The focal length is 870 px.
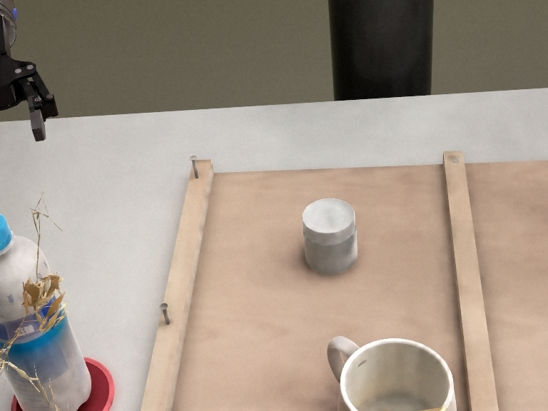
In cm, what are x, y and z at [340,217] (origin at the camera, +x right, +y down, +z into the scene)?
(6.2, 1.2, 81.8)

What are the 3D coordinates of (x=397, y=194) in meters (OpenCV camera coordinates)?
(0.130, -0.012, 0.917)

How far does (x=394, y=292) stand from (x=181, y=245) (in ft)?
0.701

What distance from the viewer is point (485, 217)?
0.878 m

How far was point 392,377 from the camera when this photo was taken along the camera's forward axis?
0.699 metres

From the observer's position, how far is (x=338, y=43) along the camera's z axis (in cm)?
108.8

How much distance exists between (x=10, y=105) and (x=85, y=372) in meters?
0.235

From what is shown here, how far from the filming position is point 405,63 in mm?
1076

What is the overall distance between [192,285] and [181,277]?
0.015 meters

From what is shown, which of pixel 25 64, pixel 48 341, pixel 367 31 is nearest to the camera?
pixel 48 341

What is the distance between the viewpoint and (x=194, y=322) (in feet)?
2.653

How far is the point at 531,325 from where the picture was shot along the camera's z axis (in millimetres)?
768

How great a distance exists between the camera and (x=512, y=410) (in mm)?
705

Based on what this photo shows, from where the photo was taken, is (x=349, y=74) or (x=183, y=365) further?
(x=349, y=74)

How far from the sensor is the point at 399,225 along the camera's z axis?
0.881m

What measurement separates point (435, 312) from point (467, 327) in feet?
0.142

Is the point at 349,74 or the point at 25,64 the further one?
the point at 349,74
